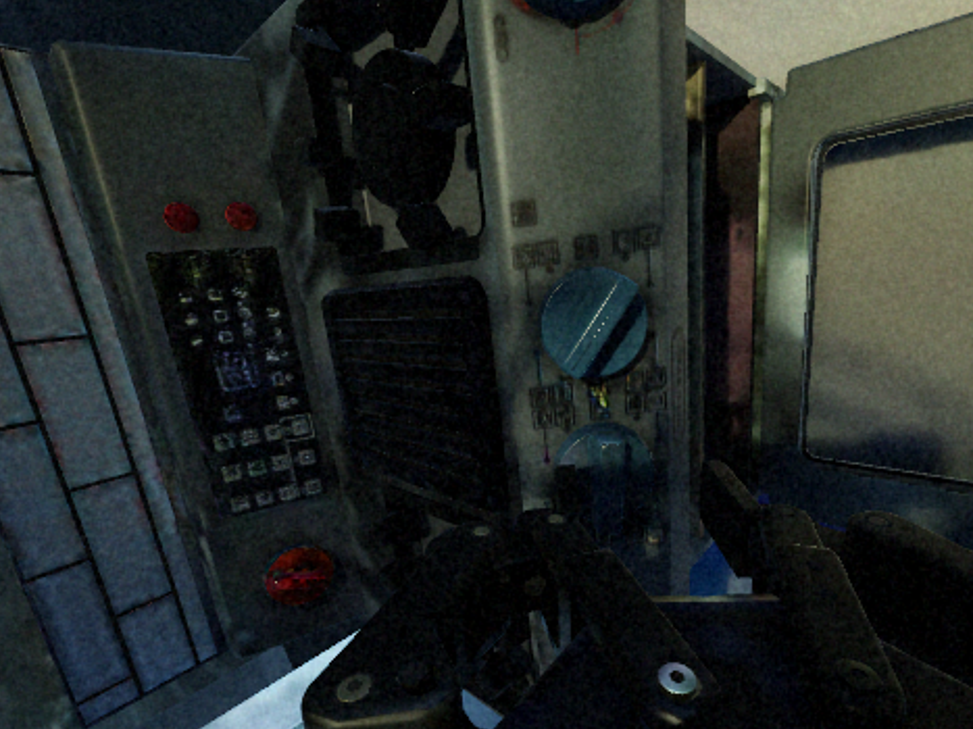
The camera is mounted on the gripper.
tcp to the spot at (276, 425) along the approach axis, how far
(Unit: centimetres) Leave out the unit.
12
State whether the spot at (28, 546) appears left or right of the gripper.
left
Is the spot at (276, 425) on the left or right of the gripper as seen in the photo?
left
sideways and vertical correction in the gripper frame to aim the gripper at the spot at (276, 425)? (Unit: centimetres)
20 to the left; 2 down
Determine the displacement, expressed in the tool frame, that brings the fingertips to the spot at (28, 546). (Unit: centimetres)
30 to the left; 6 down; 6 forward
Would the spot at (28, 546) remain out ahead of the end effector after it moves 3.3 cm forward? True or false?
True.
